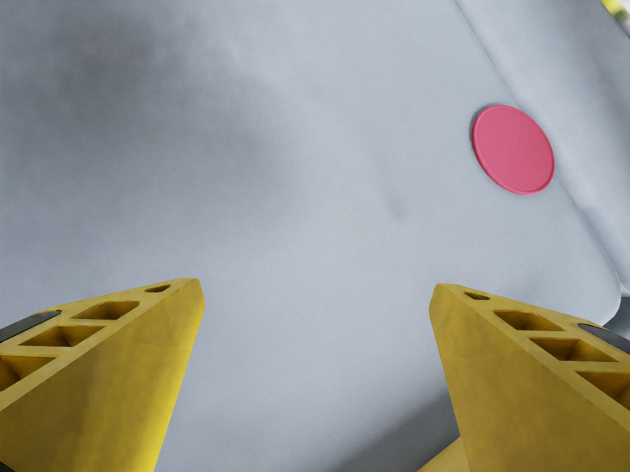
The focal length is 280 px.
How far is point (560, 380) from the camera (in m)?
0.047
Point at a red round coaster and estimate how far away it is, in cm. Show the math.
Position in the image: (504, 131)
Endpoints: (481, 111), (544, 189)
Size in pixels = sqrt((544 - 481)^2 + (189 - 111)^2) = 100 px
Actual size: about 8.9 cm
Depth = focal length * actual size / size in pixels = 280 * 8.9 / 100 = 24.9 cm
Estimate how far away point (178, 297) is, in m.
0.083
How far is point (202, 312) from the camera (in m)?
0.099
